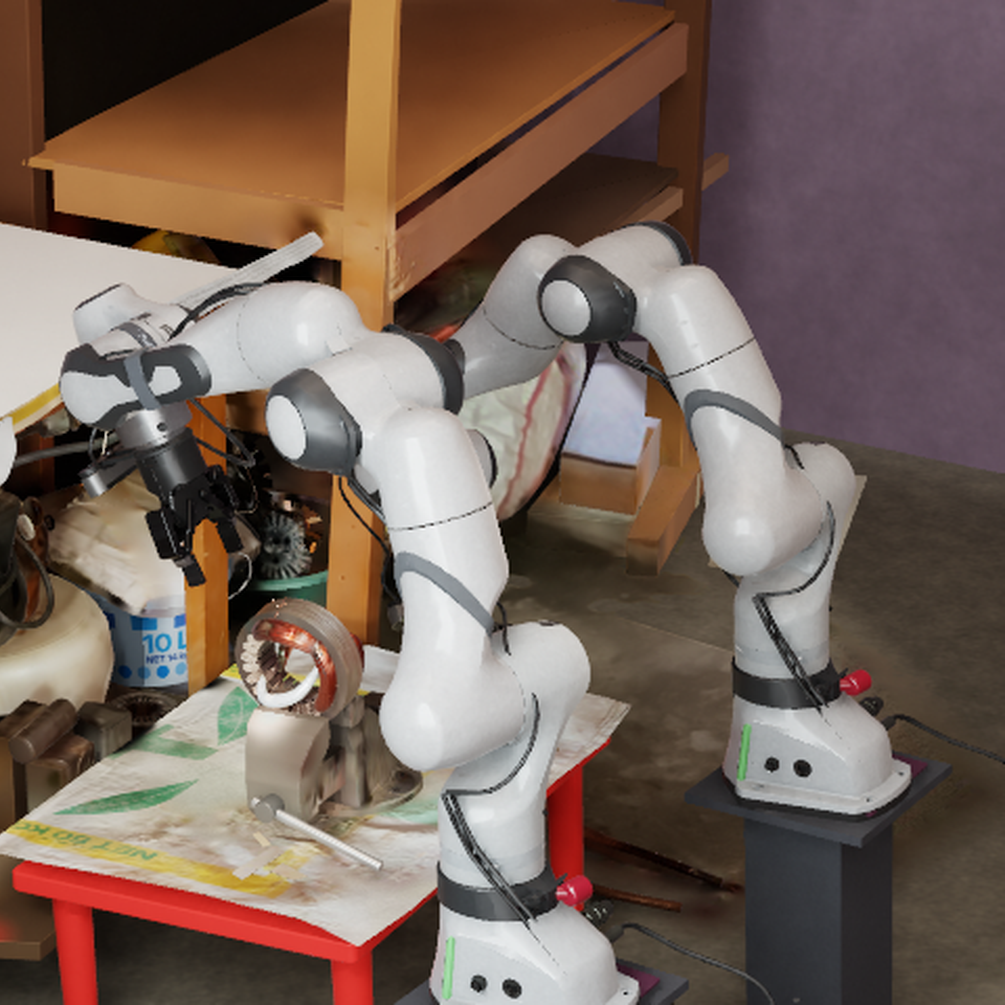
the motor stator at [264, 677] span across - 15 cm
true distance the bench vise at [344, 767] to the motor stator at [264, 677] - 15 cm
